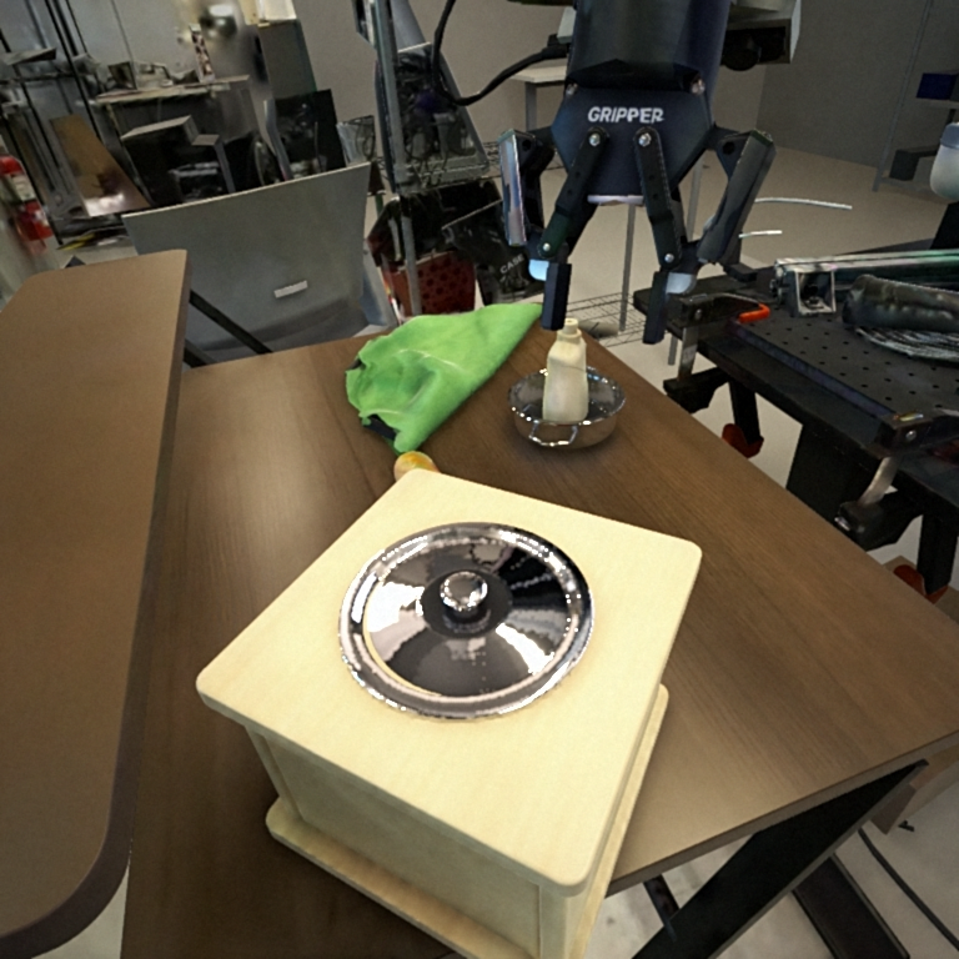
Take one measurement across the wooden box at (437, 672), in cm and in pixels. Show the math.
True span ≈ 18.2 cm
Endpoints: (365, 895), (498, 489)
Span in the image = sqrt((498 - 365)^2 + (895 - 489)^2) = 427 px
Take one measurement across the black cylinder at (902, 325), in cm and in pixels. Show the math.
True span ≈ 6.9 cm
Endpoints: (897, 353), (910, 284)
Span in the image = sqrt((910 - 897)^2 + (353 - 284)^2) = 70 px
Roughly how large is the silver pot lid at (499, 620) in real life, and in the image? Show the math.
True span ≈ 9.7 cm
Endpoints: (338, 620), (593, 620)
Span in the image = 593 - 338 = 255 px
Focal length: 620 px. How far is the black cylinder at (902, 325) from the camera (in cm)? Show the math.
Depth = focal length * true span / span in the image = 620 * 6.9 / 70 = 61.1 cm
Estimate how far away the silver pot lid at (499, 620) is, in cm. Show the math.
Depth = focal length * true span / span in the image = 620 * 9.7 / 255 = 23.6 cm
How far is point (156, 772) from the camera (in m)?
0.32
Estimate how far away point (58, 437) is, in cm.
34.4
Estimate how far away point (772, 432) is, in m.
1.80
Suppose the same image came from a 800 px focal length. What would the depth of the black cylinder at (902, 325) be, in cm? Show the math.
Depth = focal length * true span / span in the image = 800 * 6.9 / 70 = 78.9 cm
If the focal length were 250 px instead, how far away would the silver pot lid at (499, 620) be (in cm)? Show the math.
Depth = focal length * true span / span in the image = 250 * 9.7 / 255 = 9.5 cm
